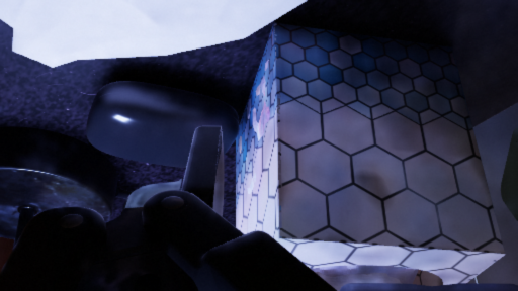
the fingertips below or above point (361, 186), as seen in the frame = Above.
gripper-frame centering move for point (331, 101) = 0.9 cm right, 4.2 cm down.
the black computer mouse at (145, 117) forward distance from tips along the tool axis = 16.8 cm.
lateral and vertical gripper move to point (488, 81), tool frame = 11.7 cm right, 5.8 cm down.
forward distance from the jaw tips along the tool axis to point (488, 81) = 20.4 cm.
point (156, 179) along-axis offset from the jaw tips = 25.7 cm.
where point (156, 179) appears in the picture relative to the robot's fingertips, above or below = Below.
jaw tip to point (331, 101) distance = 13.8 cm.
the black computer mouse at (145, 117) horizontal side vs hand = Left.
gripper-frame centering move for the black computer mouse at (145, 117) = 9.3 cm left, 6.7 cm down.
